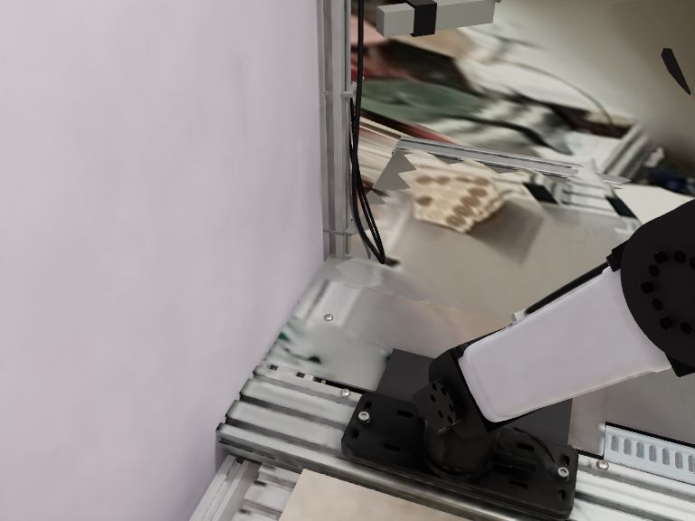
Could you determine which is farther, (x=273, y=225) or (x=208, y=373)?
(x=273, y=225)

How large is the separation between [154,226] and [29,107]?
141mm

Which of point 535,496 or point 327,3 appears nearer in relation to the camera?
point 535,496

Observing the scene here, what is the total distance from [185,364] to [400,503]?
0.217m

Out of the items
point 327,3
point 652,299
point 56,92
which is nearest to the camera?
point 652,299

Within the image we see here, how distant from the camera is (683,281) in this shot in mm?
256

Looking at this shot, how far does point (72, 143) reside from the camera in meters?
0.362

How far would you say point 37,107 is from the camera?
332mm

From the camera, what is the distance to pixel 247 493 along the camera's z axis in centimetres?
59.4

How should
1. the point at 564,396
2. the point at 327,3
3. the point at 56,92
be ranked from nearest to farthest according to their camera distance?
the point at 56,92
the point at 564,396
the point at 327,3

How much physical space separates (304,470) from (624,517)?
27.6cm

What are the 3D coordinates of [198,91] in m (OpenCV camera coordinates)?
(-0.107, -0.121, 0.474)

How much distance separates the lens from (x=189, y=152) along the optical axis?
479 mm

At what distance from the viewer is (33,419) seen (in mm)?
379

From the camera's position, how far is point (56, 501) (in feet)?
1.365

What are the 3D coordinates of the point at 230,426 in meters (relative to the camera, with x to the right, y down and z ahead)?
(-0.112, 0.159, 0.633)

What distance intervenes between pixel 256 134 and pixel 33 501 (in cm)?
33.2

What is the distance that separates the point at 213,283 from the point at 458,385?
222mm

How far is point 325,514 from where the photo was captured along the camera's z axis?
0.559 meters

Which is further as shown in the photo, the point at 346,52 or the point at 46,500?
the point at 346,52

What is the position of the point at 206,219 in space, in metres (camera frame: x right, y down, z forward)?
(-0.112, -0.033, 0.525)

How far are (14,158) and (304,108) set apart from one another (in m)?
0.382

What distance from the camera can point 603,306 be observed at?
1.061 ft
